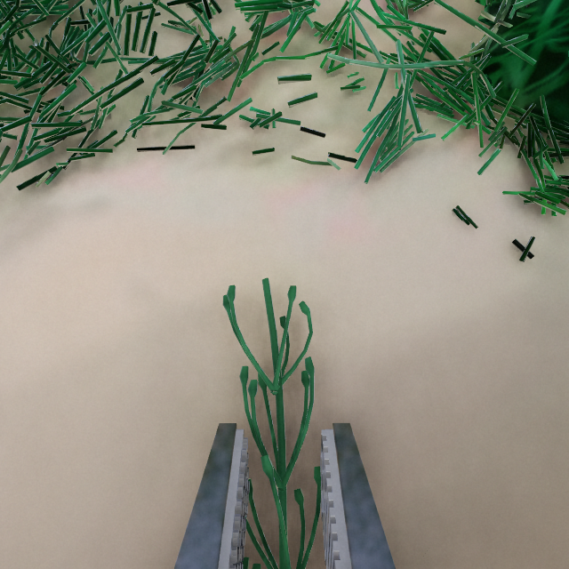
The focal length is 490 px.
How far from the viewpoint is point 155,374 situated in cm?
17.1

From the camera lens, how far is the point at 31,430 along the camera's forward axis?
0.538ft

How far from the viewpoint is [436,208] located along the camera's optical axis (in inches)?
7.70

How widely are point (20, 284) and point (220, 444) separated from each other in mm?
110

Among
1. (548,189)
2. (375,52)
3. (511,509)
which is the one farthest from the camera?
(548,189)

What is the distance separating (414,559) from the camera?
151 mm

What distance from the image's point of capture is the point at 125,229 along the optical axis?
192 millimetres

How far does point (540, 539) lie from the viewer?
15.3 centimetres

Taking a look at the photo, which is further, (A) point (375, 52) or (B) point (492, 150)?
(B) point (492, 150)

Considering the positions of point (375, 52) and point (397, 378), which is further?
point (397, 378)

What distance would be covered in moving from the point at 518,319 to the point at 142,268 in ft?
0.462

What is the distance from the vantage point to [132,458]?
0.528 ft

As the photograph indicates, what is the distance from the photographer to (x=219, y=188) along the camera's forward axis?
7.82 inches

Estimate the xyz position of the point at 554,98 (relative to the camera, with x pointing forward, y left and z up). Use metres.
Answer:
(0.207, -0.114, 0.079)

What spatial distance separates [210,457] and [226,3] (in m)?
0.213

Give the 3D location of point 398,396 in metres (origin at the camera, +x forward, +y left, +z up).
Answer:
(0.168, -0.039, -0.039)

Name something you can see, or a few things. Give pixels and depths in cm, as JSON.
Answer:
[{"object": "green plant stem", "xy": [281, 472], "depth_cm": 13.3}]

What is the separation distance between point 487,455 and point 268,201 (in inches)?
4.77
